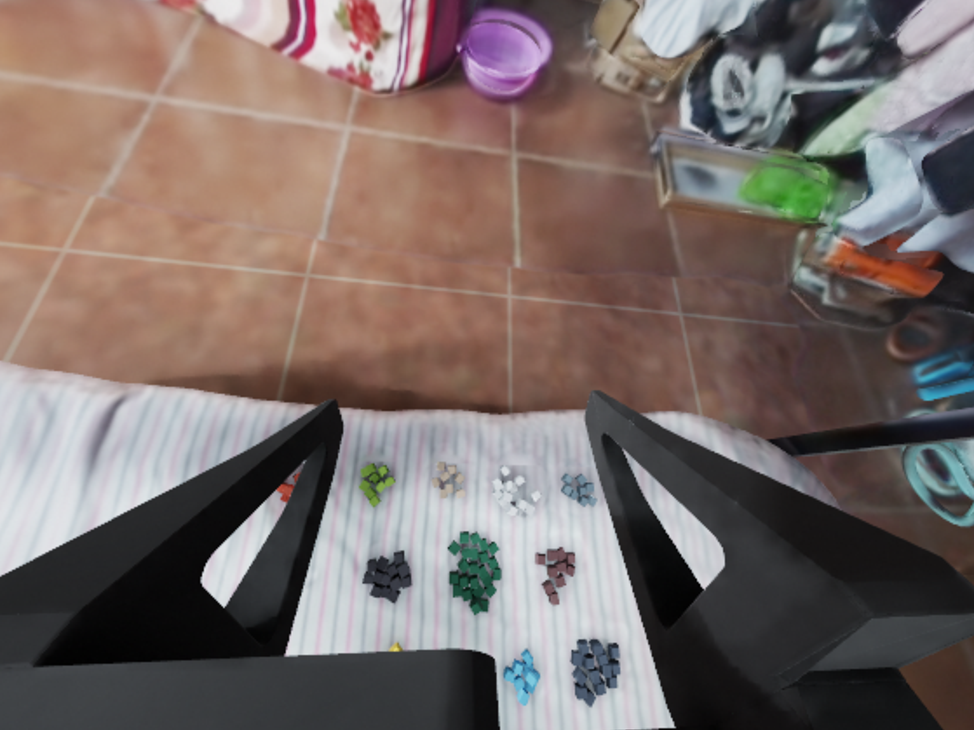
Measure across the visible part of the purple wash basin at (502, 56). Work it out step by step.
Physical size ≈ 28.5 cm
Opposite edges: (465, 40), (531, 73)
Size in the image = √((531 − 465)² + (73 − 40)²) = 74 px
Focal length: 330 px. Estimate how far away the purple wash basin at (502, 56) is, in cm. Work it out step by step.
Distance from the camera = focal length × physical size / size in the image = 330 × 28.5 / 74 = 127.1 cm
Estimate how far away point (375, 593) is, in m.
0.342
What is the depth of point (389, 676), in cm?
3.6
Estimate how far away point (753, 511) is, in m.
0.054
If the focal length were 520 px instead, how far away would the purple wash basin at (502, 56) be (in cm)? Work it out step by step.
Distance from the camera = focal length × physical size / size in the image = 520 × 28.5 / 74 = 200.3 cm
